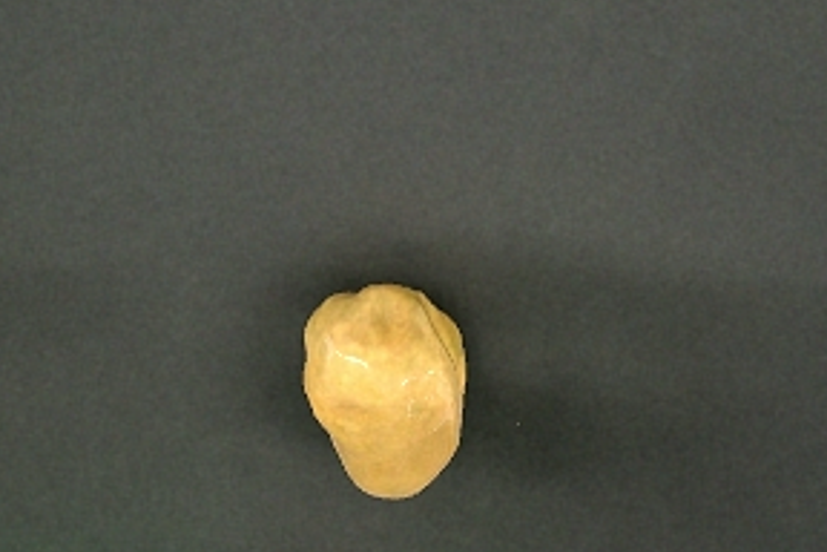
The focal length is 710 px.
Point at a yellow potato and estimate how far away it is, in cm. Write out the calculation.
Pixel: (380, 409)
Edge pixels: (384, 285), (384, 497)
Size in pixels = 497 - 285 = 212 px
Actual size ≈ 8.5 cm
Depth = focal length × actual size / size in pixels = 710 × 8.5 / 212 = 28.5 cm
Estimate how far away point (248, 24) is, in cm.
23.9
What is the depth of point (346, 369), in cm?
25.8
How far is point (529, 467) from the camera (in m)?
0.364
